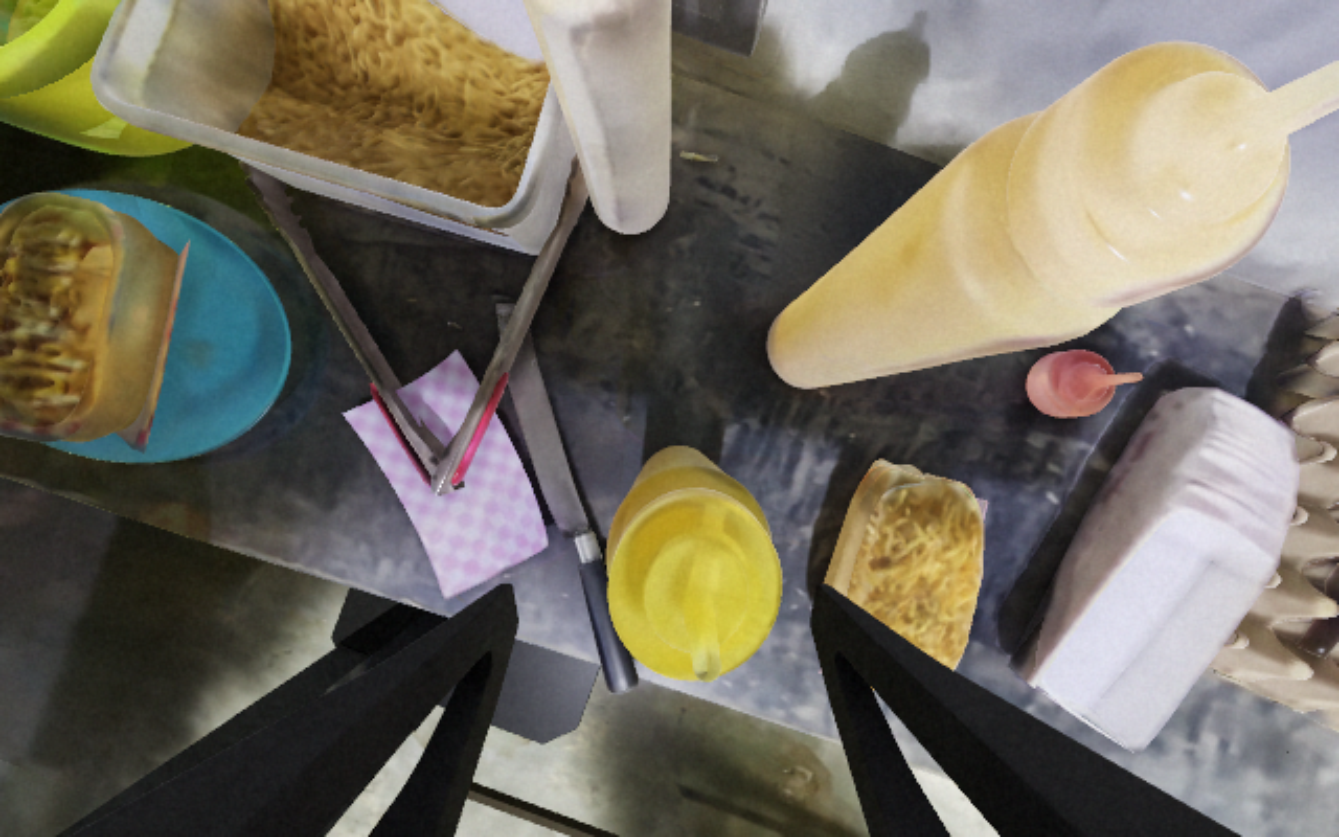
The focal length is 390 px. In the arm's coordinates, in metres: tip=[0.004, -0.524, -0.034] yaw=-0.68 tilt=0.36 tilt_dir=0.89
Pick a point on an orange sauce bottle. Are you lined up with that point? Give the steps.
Orange sauce bottle: at (934, 285)
Spot straight below the gripper: (664, 592)
Error right in the image ≈ 0.088 m
Error up in the image ≈ 0.093 m
Image right, in the arm's axes = (cos(yaw), sin(yaw)) = (cos(-0.68), sin(-0.68)) = (0.778, -0.629)
Image up, in the arm's axes = (-sin(yaw), cos(yaw)) = (0.629, 0.778)
Move = error right * image right + error up * image up = 0.088 * (0.778, -0.629) + 0.093 * (0.629, 0.778) = (0.127, 0.017) m
New position = tip + move = (0.004, -0.524) + (0.127, 0.017) = (0.131, -0.507) m
Length of the move = sqrt(0.127^2 + 0.017^2) = 0.128 m
Lined up (within 0.02 m)? 0.128 >= 0.02, so no
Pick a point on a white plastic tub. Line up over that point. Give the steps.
White plastic tub: at (176, 57)
Spot straight below the gripper: (664, 592)
Error right in the image ≈ -0.309 m
Error up in the image ≈ 0.274 m
Image right, in the arm's axes = (cos(yaw), sin(yaw)) = (cos(-0.68), sin(-0.68)) = (0.778, -0.629)
Image up, in the arm's axes = (-sin(yaw), cos(yaw)) = (0.629, 0.778)
Move = error right * image right + error up * image up = -0.309 * (0.778, -0.629) + 0.274 * (0.629, 0.778) = (-0.068, 0.408) m
New position = tip + move = (0.004, -0.524) + (-0.068, 0.408) = (-0.064, -0.116) m
Length of the move = sqrt((-0.068)^2 + 0.408^2) = 0.414 m
Lined up already (within 0.02 m)? 0.414 >= 0.02, so no
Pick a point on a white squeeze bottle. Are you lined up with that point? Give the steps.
White squeeze bottle: at (616, 114)
Spot straight below the gripper: (664, 592)
Error right in the image ≈ -0.027 m
Error up in the image ≈ 0.200 m
Image right, in the arm's axes = (cos(yaw), sin(yaw)) = (cos(-0.68), sin(-0.68)) = (0.778, -0.629)
Image up, in the arm's axes = (-sin(yaw), cos(yaw)) = (0.629, 0.778)
Move = error right * image right + error up * image up = -0.027 * (0.778, -0.629) + 0.200 * (0.629, 0.778) = (0.105, 0.173) m
New position = tip + move = (0.004, -0.524) + (0.105, 0.173) = (0.109, -0.351) m
Length of the move = sqrt(0.105^2 + 0.173^2) = 0.202 m
Lined up (within 0.02 m)? 0.202 >= 0.02, so no
